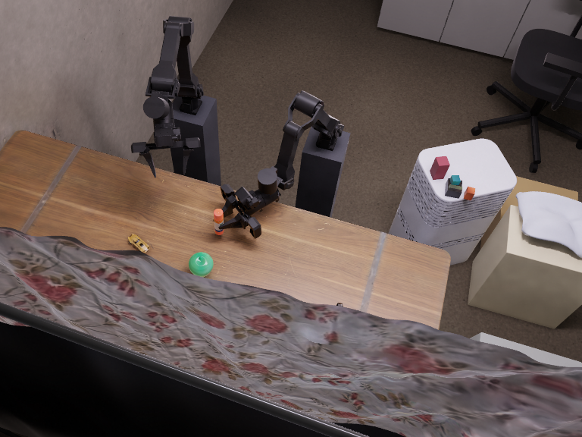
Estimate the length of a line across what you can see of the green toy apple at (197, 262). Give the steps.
True span ≈ 6.8 cm
Opposite edges: (189, 260), (212, 267)
Apparent span = √((212 - 189)² + (267 - 260)²) = 24 px
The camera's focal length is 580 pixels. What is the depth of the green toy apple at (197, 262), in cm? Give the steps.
Distance from the camera = focal length · true span / apparent span = 580 · 6.8 / 24 = 164.3 cm
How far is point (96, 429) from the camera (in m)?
1.302
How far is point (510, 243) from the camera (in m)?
2.303
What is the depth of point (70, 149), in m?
1.930
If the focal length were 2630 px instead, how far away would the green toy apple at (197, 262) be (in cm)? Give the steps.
Distance from the camera = focal length · true span / apparent span = 2630 · 6.8 / 24 = 745.2 cm
